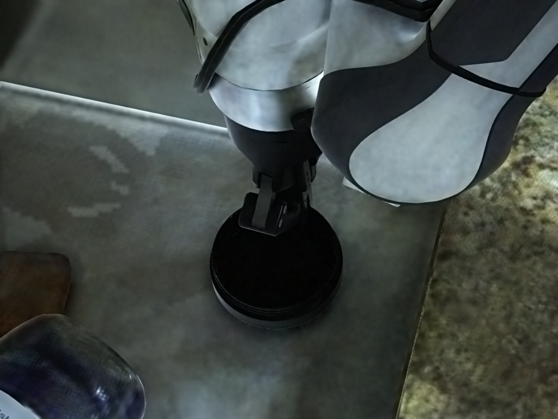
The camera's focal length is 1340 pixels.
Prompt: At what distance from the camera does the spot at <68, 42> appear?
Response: 1044 mm.

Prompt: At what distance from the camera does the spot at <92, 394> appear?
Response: 861 mm.

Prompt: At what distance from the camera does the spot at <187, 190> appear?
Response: 1039 mm.

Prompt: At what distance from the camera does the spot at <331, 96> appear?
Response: 665 mm.

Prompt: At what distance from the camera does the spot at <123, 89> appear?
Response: 1068 mm.

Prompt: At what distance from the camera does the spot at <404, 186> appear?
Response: 675 mm.

